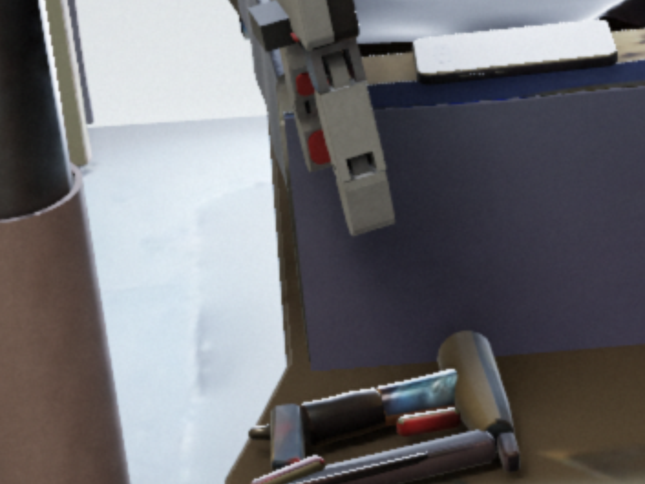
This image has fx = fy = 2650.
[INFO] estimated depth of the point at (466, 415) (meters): 2.1
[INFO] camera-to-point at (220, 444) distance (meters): 3.8
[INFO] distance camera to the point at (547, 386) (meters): 2.2
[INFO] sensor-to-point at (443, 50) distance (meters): 2.2
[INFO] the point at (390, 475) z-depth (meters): 2.1
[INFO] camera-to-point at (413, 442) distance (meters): 2.2
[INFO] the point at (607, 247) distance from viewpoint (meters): 2.2
